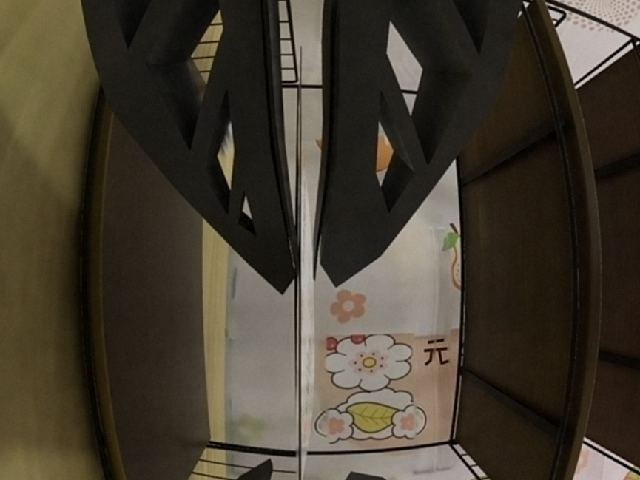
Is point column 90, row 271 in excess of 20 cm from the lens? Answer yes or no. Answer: no
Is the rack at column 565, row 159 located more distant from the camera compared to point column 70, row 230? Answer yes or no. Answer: yes
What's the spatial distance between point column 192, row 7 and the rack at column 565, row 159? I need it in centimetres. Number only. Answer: 21
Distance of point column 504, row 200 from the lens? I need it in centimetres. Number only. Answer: 27
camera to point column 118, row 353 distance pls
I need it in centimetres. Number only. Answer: 17
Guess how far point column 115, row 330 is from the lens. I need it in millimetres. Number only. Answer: 164
